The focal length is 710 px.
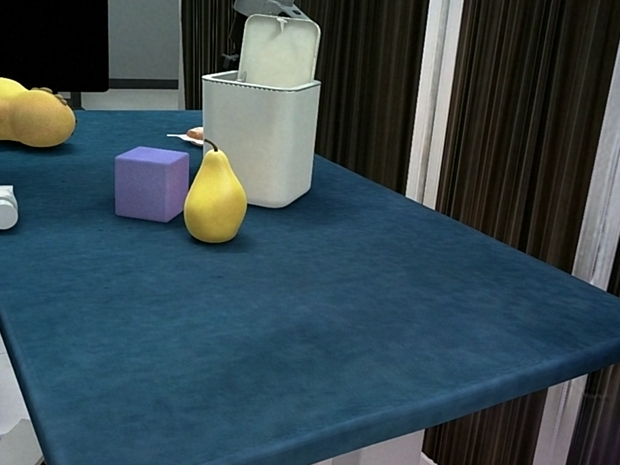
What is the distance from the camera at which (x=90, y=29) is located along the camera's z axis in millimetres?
2484

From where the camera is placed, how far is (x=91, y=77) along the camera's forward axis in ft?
8.325

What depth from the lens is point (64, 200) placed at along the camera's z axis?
946 millimetres

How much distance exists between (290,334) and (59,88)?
212.9 cm

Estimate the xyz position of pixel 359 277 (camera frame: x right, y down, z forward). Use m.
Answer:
(0.055, 0.050, 0.773)

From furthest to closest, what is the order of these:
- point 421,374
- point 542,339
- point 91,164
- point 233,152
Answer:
point 91,164 → point 233,152 → point 542,339 → point 421,374

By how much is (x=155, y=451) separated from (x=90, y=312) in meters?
0.216

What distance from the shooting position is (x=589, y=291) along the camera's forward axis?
2.583ft

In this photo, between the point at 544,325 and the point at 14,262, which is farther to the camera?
the point at 14,262

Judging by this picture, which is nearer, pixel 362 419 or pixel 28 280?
pixel 362 419

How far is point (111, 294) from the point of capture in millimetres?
687

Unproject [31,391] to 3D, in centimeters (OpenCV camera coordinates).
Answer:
(-20.3, 11.6, 52.6)

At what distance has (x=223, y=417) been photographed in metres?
0.509

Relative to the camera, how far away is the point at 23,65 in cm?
241.7

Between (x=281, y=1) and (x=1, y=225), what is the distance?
21.50 inches

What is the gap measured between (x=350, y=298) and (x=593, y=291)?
0.288 meters

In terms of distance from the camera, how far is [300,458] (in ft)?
1.621
